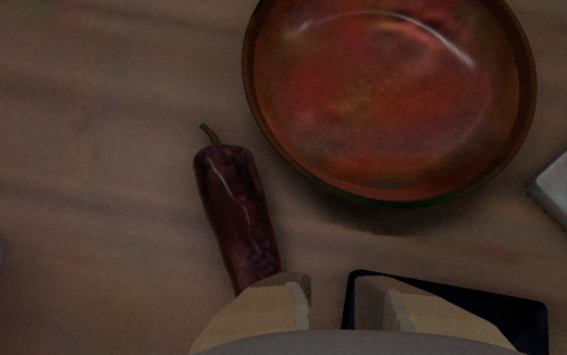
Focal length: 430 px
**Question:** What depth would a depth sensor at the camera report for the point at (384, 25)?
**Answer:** Roughly 347 millimetres from the viewpoint.

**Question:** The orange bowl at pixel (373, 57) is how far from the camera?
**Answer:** The orange bowl at pixel (373, 57) sits about 339 millimetres away.

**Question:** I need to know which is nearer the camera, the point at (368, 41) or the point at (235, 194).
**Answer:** That would be the point at (235, 194).

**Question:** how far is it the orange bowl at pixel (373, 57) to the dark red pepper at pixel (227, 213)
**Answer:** It's about 174 millimetres.

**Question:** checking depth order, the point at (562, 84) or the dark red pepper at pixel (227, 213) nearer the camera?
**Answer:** I'd say the dark red pepper at pixel (227, 213).

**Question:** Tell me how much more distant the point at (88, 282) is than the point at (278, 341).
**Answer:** Roughly 236 millimetres farther from the camera.

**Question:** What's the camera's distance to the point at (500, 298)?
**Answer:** Maybe 275 millimetres.

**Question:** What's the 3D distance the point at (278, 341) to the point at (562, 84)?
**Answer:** About 380 millimetres, straight-line.

